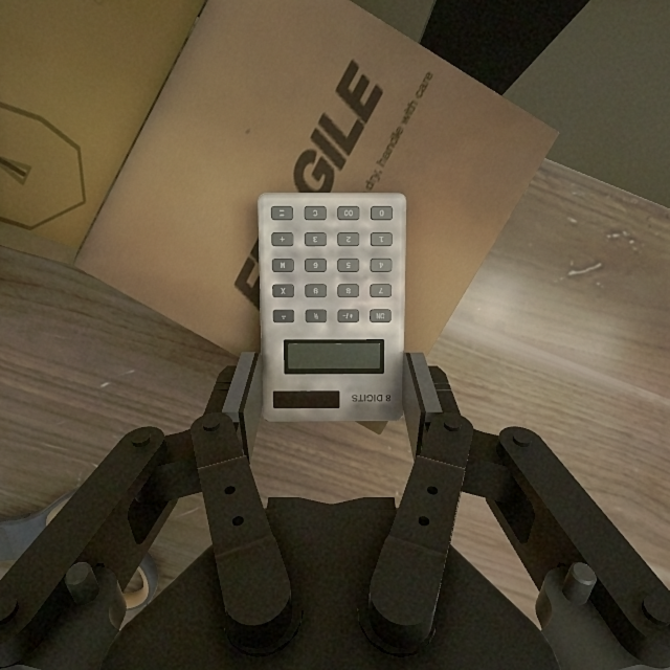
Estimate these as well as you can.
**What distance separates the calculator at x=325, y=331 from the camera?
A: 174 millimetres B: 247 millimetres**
A: 174 millimetres

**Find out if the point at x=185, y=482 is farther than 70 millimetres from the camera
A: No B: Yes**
B: Yes

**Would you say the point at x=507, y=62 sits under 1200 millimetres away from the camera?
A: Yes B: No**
A: Yes

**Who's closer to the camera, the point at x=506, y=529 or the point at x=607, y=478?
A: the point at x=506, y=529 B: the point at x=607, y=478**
A: the point at x=506, y=529

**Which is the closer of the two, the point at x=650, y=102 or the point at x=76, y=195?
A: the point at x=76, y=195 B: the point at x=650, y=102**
A: the point at x=76, y=195

